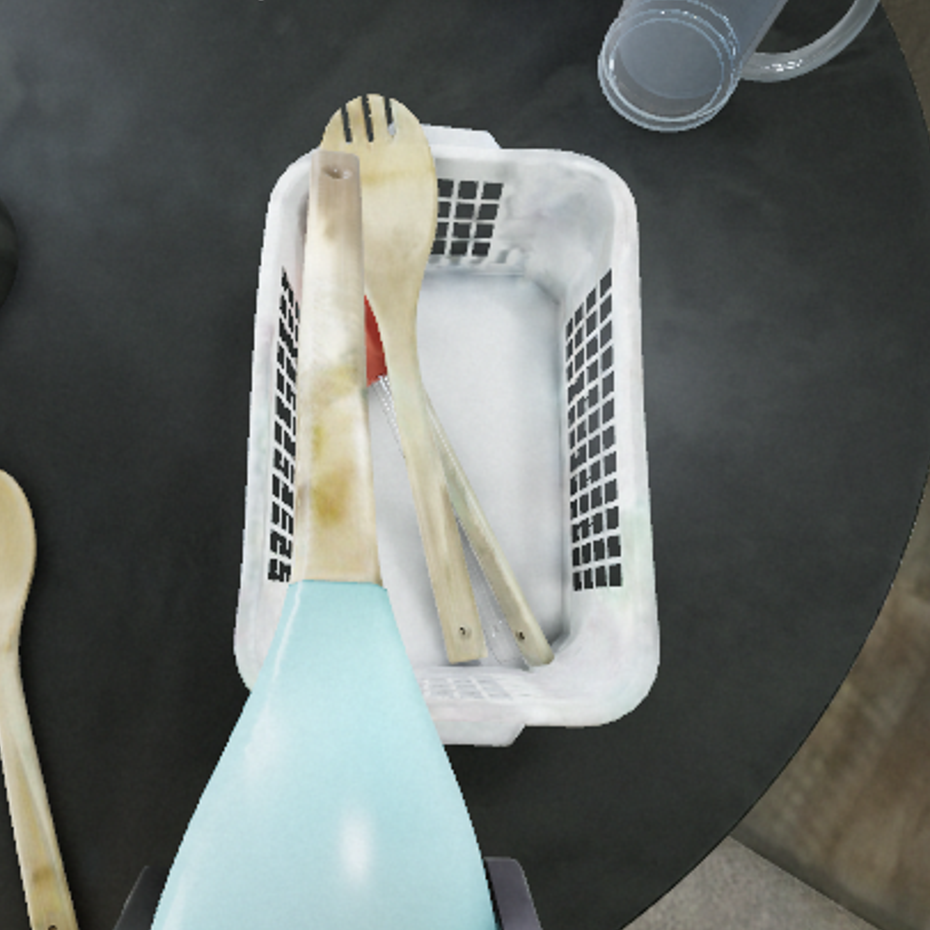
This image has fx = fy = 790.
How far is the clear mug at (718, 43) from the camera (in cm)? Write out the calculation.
Actual size: about 14.2 cm
Endpoints: (603, 43), (846, 43)
Apparent size = 846 - 603 = 243 px
Depth = focal length * actual size / apparent size = 790 * 14.2 / 243 = 46.2 cm
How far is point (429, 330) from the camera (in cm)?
51.2
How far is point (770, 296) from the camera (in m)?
0.51
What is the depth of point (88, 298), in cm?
52.3
